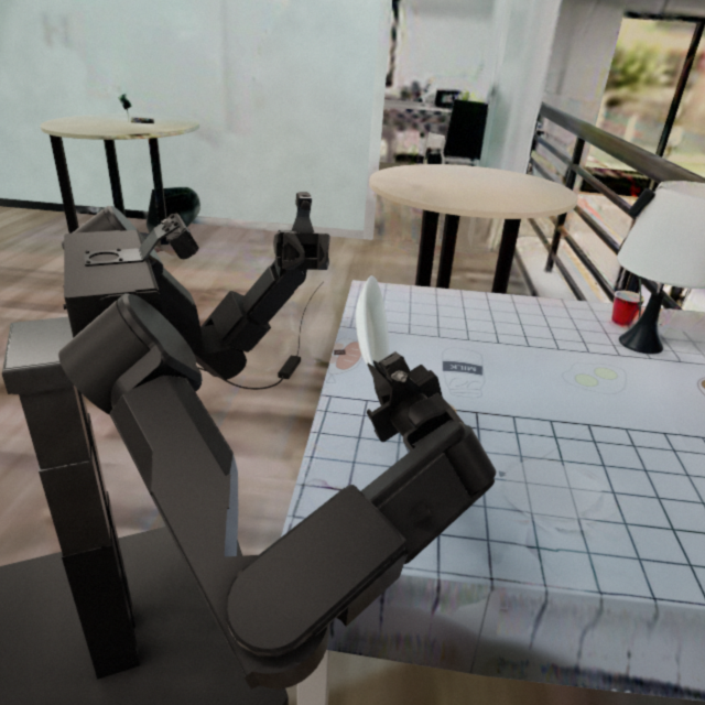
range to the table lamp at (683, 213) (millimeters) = 1162
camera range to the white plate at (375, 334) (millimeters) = 913
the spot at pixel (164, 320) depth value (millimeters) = 752
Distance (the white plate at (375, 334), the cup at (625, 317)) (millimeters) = 836
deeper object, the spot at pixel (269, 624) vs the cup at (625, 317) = cup at (625, 317)
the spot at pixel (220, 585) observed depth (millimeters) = 509
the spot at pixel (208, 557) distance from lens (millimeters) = 524
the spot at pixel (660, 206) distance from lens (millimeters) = 1197
